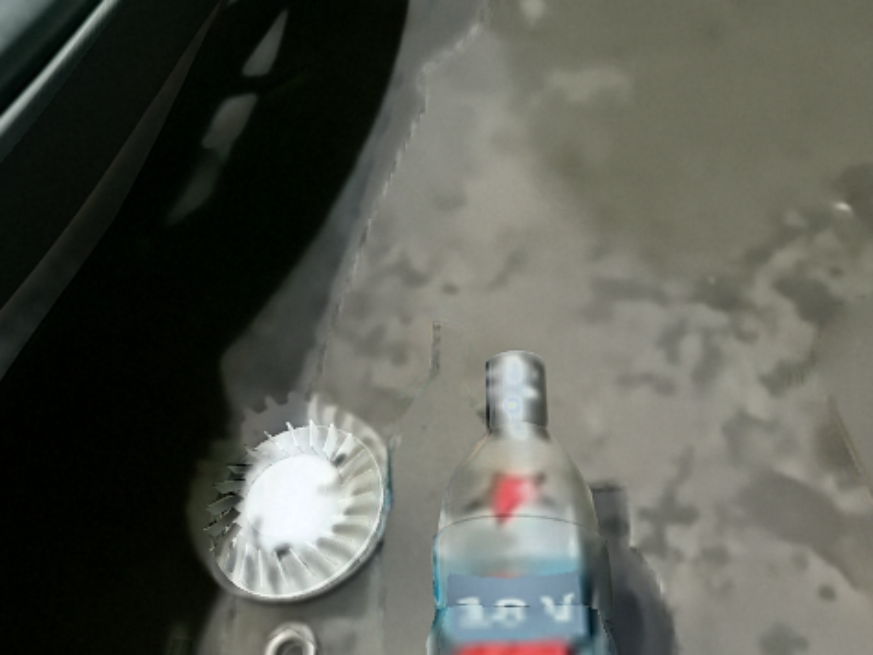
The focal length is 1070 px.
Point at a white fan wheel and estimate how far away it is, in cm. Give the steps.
Position in the image: (290, 509)
Opposite edges: (226, 575), (360, 442)
Size in the image = sqrt((360 - 226)^2 + (575 - 442)^2) = 189 px
Actual size: about 11.5 cm
Depth = focal length * actual size / size in the image = 1070 * 11.5 / 189 = 65.1 cm
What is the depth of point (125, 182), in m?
0.608
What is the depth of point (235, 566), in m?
0.659
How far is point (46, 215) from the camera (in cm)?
43.3
